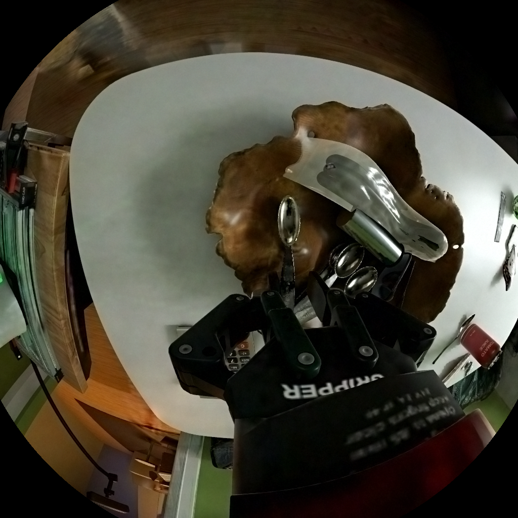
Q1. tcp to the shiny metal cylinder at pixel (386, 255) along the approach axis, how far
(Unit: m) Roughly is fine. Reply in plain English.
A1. The forward offset of the shiny metal cylinder at pixel (386, 255) from the gripper's fingertips along the gripper's axis is 0.02 m.

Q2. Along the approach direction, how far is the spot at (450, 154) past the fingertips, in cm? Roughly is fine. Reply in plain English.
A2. Ignoring sideways offset, the spot at (450, 154) is ahead of the fingertips along the tool axis by 6 cm.

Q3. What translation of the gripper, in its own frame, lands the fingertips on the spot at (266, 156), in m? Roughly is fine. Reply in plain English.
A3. In the gripper frame, the offset from the fingertips to the spot at (266, 156) is 0.02 m to the left, 0.10 m up and 0.01 m forward.

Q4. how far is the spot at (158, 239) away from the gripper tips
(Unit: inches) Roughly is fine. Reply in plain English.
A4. The separation between the fingertips and the spot at (158, 239) measures 6 in.

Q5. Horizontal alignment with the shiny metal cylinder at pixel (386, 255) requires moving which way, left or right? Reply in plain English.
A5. To bring the tool in line with the shiny metal cylinder at pixel (386, 255), nudge it right.

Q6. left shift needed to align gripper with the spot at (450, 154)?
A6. no

